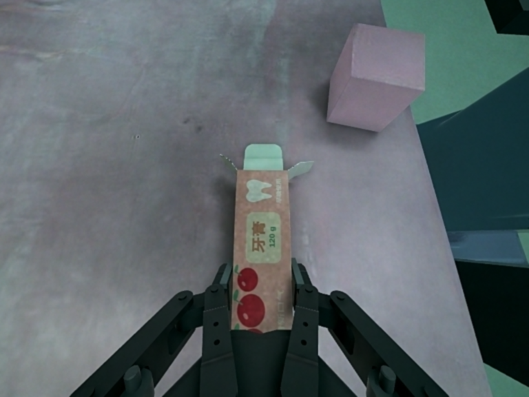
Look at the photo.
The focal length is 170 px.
How wide is the pink cube block where the fingers would close on it? Tell me briefly.
The pink cube block has a width of 9.7 cm.
What distance separates the toothpaste box from the camera? Tell me briefly.
In camera coordinates, the toothpaste box has a depth of 13.0 cm.
